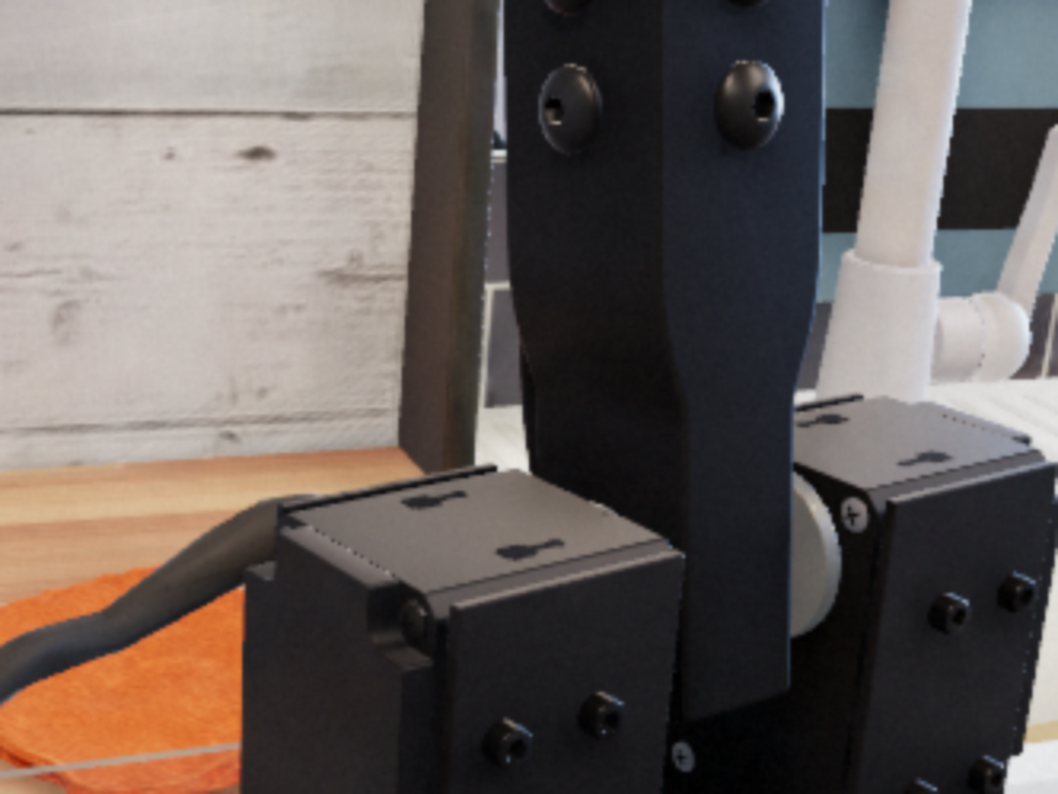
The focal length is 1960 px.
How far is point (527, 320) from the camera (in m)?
0.215
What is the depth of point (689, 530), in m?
0.205
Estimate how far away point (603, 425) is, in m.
0.212
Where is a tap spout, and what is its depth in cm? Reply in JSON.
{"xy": [932, 68], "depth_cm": 67.0}
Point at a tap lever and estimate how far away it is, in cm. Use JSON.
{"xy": [1050, 186], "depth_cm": 71.2}
